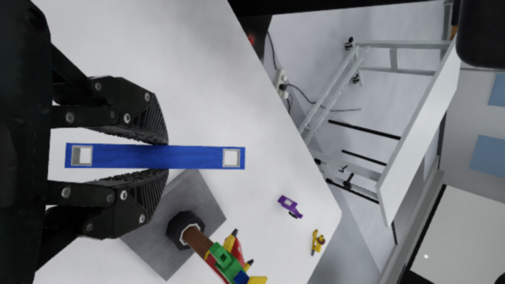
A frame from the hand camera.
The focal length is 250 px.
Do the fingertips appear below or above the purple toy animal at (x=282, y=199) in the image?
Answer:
Above.
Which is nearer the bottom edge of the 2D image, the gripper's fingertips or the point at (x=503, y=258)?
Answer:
The point at (x=503, y=258).
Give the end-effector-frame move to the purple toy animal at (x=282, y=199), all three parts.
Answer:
10.2 centimetres to the right, 9.0 centimetres down, 36.5 centimetres forward.
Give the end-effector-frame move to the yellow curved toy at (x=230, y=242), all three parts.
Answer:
3.8 centimetres to the right, 9.4 centimetres down, 9.1 centimetres forward.
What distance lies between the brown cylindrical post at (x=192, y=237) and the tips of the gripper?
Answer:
Approximately 16.9 centimetres.
